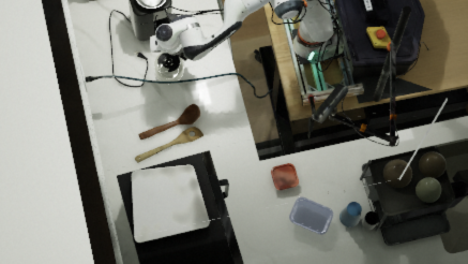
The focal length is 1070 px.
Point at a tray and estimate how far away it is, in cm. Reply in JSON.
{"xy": [161, 202], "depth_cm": 397.8}
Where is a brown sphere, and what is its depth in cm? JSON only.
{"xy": [434, 169], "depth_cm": 411.0}
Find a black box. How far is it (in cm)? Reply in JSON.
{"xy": [367, 5], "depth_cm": 459.9}
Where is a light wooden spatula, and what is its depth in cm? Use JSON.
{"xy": [182, 138], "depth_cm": 444.0}
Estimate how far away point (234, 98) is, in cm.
451.8
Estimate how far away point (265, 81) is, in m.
5.537
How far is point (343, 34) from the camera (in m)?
4.716
